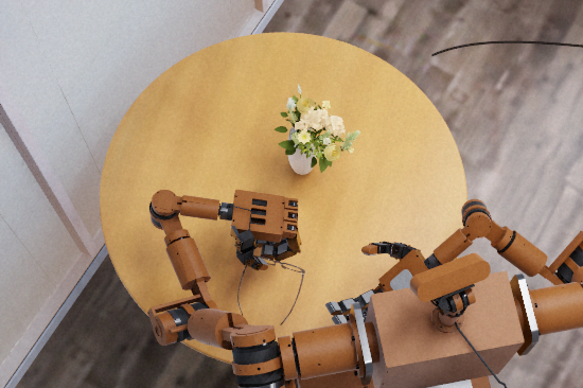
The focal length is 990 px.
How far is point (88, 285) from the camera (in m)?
3.371
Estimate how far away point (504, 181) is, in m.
3.641
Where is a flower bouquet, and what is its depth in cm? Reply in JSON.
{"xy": [316, 118], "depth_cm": 249.3}
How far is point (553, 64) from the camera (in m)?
3.808
